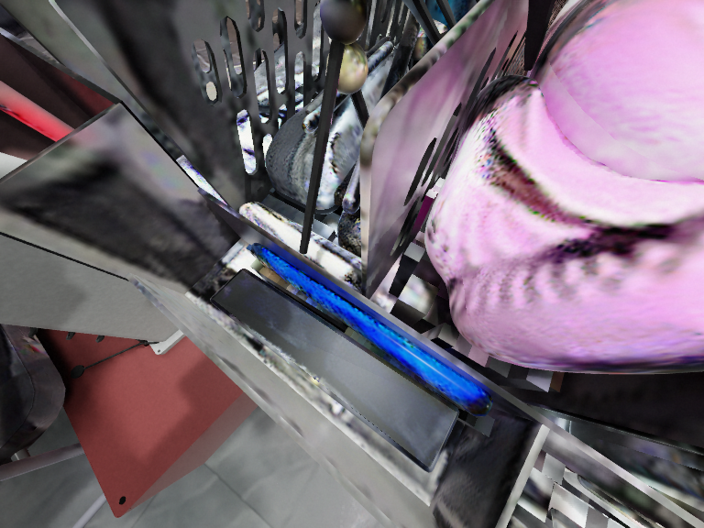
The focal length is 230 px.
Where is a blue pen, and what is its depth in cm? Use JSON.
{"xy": [460, 395], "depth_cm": 7.0}
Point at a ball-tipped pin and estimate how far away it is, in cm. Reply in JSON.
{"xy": [341, 16], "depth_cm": 4.3}
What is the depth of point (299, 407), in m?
0.086
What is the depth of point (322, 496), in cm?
67.1
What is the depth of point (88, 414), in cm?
49.9
